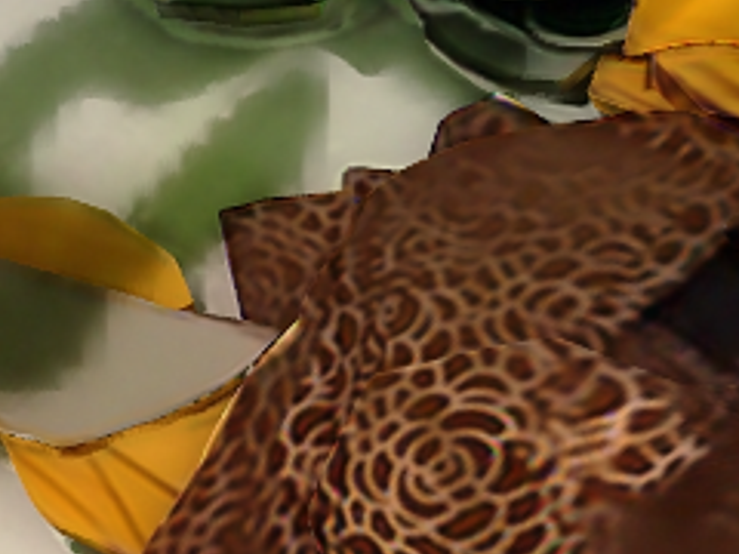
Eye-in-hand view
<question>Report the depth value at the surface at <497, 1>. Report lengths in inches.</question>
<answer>Roughly 21.1in from the viewpoint.</answer>
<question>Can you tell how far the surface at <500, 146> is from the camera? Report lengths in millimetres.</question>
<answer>495mm or so.</answer>
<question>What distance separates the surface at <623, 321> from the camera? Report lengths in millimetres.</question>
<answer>Maybe 455mm.</answer>
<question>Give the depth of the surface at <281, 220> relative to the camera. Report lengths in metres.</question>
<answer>Maybe 0.516m.</answer>
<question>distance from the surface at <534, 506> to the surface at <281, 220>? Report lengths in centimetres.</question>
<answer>Just about 12.5cm.</answer>
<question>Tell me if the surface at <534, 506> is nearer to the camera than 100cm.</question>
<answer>Yes.</answer>
